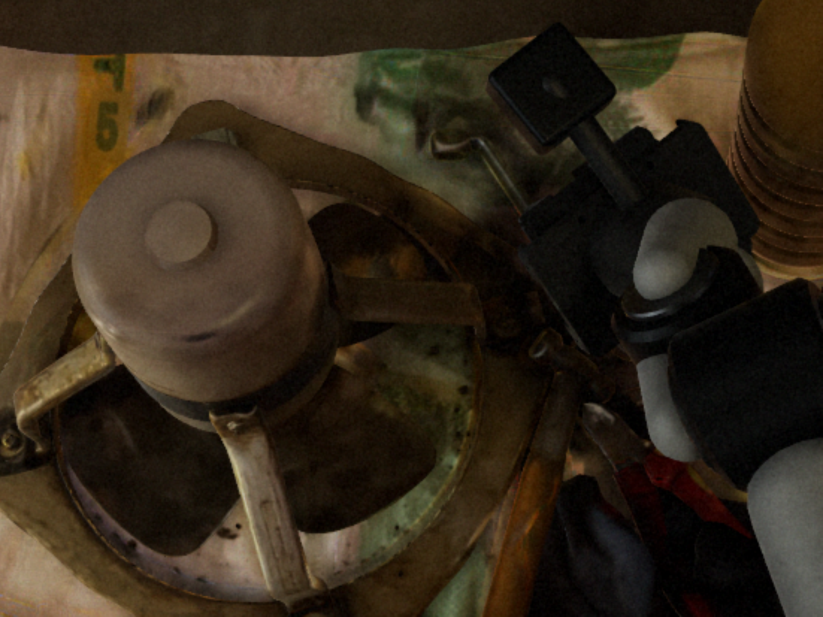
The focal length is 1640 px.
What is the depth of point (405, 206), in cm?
92.8
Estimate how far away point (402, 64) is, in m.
0.967
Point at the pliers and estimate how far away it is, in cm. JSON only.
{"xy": [625, 450], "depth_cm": 85.8}
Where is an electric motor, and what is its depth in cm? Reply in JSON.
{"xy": [165, 233], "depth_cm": 69.7}
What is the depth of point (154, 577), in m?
0.871
